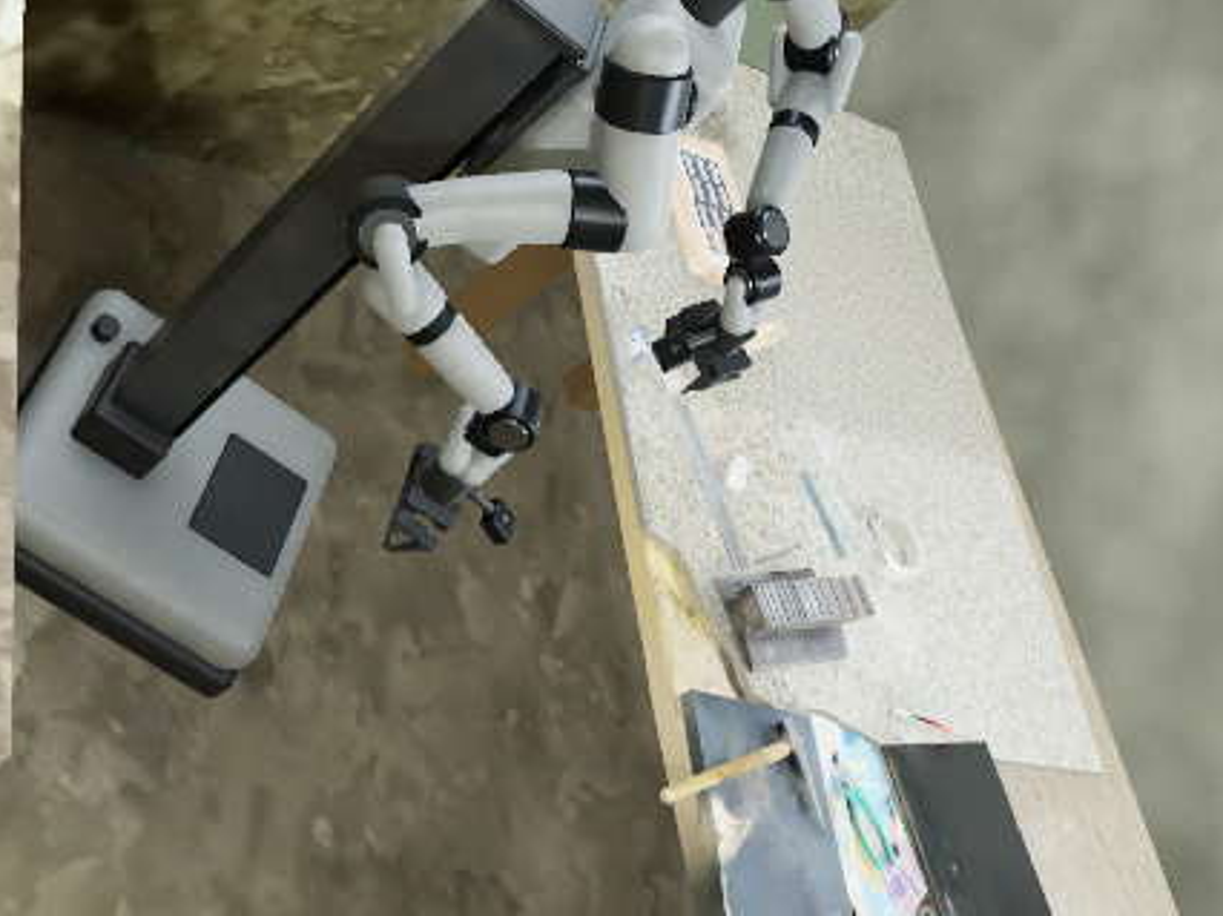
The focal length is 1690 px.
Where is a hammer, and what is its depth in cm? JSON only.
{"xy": [788, 733], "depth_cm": 198.8}
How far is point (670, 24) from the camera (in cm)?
172.4
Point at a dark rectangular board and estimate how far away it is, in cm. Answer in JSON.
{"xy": [767, 868], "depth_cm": 189.1}
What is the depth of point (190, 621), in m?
2.45
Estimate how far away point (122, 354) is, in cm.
249.6
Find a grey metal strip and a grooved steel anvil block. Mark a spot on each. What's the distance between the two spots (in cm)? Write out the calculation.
Grey metal strip: pixel (690, 429), depth: about 222.0 cm
Grooved steel anvil block: pixel (779, 604), depth: about 204.2 cm
Difference across the image: about 22.2 cm
Depth difference = 222.0 - 204.2 = 17.8 cm
Distance = sqrt(difference across the image^2 + depth difference^2) = sqrt(22.2^2 + 17.8^2) = 28.5 cm
